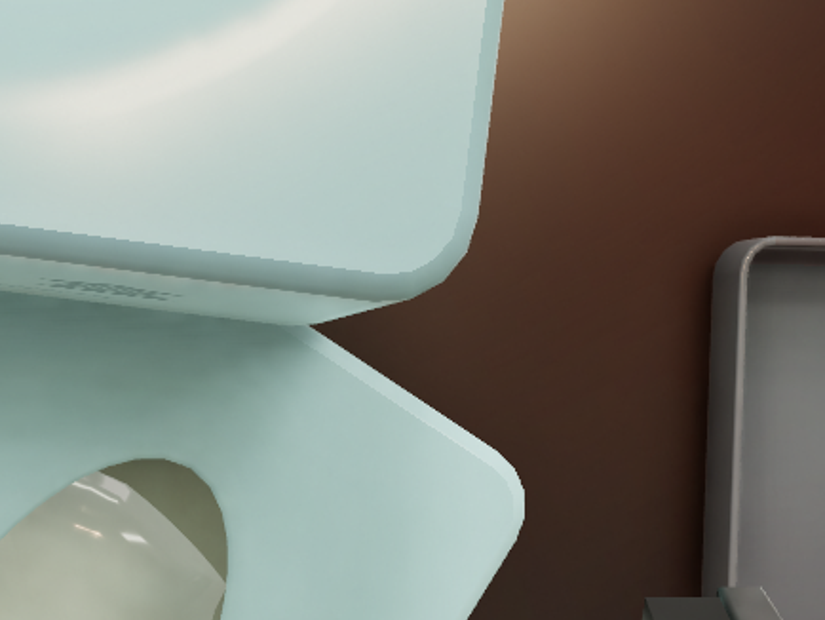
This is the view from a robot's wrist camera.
[request] how far r the fingers from pixel 219,387
No need to be exact. Tell me briefly.
[reply] Distance from the fingertips to pixel 219,387: 7 cm.
[request] left or right for pixel 299,16
Use a full sentence.
[reply] From the hand's current position, pixel 299,16 is to the right.
[request] Determine whether pixel 115,352 is within 3 cm of the end-effector fingertips.
[reply] Nope
[request] If the hand keeps moving straight where it points, how far until the fingertips are level with pixel 299,16? No need to be exact. Use a full sentence.
[reply] The axial distance from the jaws to pixel 299,16 is 2 cm.
